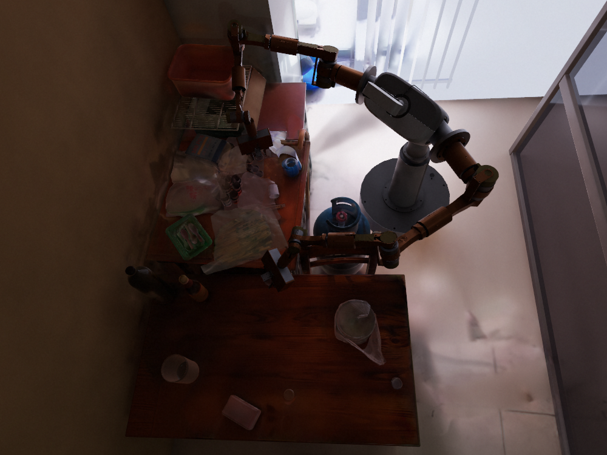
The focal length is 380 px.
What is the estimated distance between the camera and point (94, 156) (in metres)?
1.383

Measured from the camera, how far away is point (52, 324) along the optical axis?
1.225 metres

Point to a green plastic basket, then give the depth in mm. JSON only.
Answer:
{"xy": [190, 217], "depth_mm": 1799}

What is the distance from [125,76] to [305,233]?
0.968m

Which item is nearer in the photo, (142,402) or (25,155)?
(25,155)

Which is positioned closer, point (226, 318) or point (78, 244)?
point (78, 244)

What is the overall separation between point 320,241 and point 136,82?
1049 millimetres

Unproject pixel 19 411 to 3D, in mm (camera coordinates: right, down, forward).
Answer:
(-819, 529, 1114)

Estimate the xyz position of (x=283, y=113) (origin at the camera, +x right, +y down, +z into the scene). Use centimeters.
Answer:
(-11.1, -62.6, 210.9)

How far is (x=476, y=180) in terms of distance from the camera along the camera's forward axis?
130.4 cm

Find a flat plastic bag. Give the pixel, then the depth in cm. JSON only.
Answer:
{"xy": [246, 200], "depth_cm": 182.6}

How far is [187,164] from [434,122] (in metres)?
1.203

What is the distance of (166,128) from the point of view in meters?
1.915

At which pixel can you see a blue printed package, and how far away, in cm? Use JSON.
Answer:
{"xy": [206, 151], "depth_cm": 195.0}

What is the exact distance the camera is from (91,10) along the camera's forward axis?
4.358 feet

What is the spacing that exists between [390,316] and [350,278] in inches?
9.45

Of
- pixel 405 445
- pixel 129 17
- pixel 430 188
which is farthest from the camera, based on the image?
pixel 430 188

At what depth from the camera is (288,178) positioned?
190.5cm

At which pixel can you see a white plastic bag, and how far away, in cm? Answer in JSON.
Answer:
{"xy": [180, 198], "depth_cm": 179.7}

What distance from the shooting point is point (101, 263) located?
145.6cm

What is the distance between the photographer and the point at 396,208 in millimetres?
2318
